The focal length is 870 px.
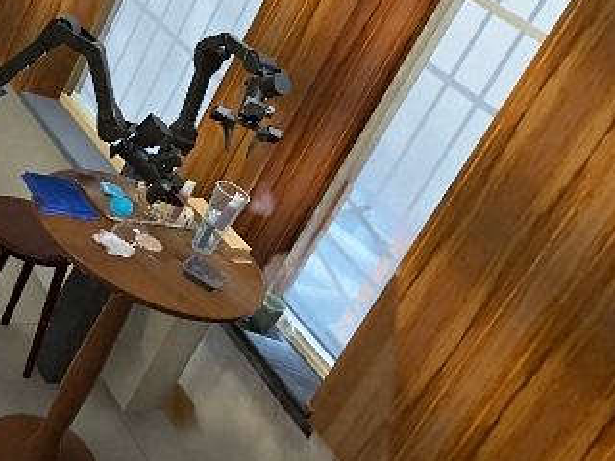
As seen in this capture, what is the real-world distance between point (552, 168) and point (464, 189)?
0.24 metres

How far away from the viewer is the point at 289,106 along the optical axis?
242.3cm

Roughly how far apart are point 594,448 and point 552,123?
0.74 m

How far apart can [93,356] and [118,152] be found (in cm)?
54.1

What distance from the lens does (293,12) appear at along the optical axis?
2.45m

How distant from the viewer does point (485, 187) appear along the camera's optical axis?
7.070 feet

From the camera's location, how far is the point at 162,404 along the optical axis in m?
2.89

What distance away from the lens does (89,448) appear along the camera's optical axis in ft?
8.30

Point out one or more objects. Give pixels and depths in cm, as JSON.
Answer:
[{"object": "grey plastic container", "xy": [198, 275], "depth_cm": 209.4}, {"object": "metal tray", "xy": [89, 189], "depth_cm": 218.2}]

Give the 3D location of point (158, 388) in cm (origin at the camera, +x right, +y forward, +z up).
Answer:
(-48.0, 282.3, -51.1)

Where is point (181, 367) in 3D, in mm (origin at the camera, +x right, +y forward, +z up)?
(-406, 2828, -444)

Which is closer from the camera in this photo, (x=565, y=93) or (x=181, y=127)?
(x=565, y=93)

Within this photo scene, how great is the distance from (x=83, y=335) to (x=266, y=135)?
925 mm

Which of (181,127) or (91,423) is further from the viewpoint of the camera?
(91,423)

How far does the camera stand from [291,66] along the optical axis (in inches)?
95.83

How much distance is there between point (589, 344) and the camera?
1.94m

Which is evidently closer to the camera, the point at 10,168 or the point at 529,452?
the point at 529,452

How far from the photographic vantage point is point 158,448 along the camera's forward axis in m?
2.72
